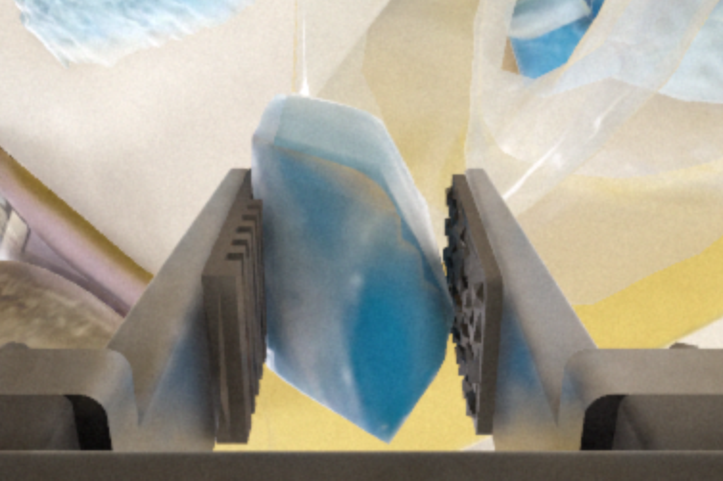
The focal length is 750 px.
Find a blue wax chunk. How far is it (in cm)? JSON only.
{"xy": [321, 184], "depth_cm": 10.5}
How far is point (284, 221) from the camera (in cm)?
10.7
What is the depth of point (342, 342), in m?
0.112
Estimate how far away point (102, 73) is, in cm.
37.1
